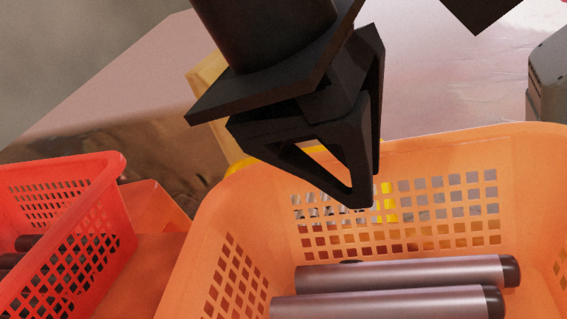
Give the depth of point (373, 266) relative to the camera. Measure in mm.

Roughly 279 millimeters

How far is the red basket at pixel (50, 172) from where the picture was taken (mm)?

Roughly 430 millimeters

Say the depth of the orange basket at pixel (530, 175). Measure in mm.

Roughly 251 millimeters

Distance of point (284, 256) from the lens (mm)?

Roughly 309 millimeters

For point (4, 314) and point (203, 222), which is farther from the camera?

Point (4, 314)

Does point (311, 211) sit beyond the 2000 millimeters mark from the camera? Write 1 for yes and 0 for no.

0

